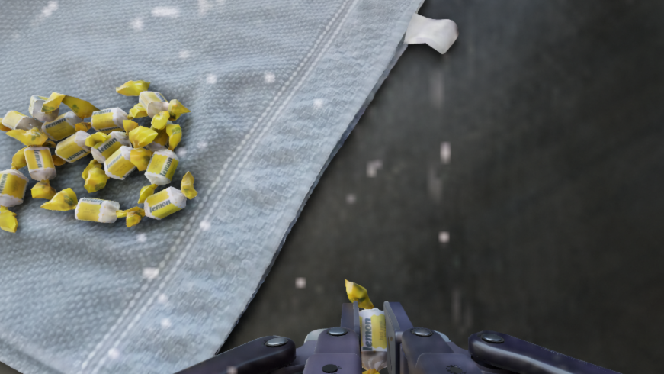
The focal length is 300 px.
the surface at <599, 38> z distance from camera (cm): 25.9
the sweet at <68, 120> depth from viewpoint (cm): 22.6
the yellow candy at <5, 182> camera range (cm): 21.1
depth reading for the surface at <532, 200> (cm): 21.3
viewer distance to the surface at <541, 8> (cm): 27.2
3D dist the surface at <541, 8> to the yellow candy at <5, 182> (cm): 45.0
